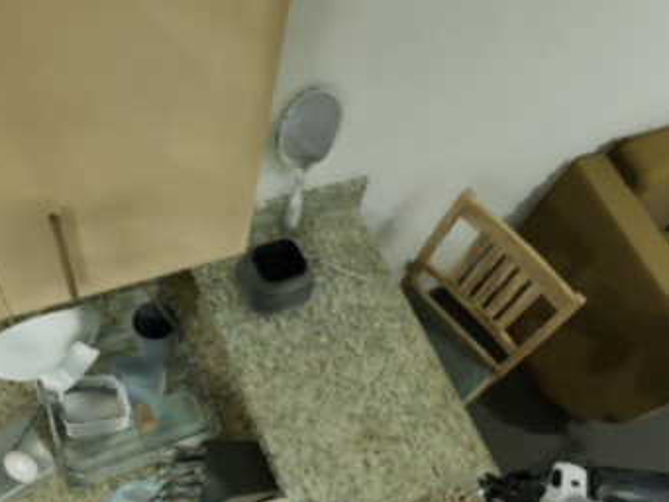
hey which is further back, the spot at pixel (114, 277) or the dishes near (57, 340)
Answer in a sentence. Of the pair the spot at pixel (114, 277) and the dishes near (57, 340), the one farther out is the dishes near (57, 340).
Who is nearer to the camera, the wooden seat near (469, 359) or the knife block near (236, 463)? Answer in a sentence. In the depth comparison of the wooden seat near (469, 359) and the knife block near (236, 463), the closer one is the knife block.
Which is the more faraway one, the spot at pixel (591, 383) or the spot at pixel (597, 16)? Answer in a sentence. Of the spot at pixel (591, 383) and the spot at pixel (597, 16), the one with the larger depth is the spot at pixel (591, 383).
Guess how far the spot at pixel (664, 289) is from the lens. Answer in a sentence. The camera sees the spot at pixel (664, 289) at a depth of 2.09 m.
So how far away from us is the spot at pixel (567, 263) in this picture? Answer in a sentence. The z-distance from the camera to the spot at pixel (567, 263) is 2.44 m.
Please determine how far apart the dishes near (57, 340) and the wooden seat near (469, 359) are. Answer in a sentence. Going straight from the dishes near (57, 340) to the wooden seat near (469, 359) covers 1.23 m.
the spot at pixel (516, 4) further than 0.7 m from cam yes
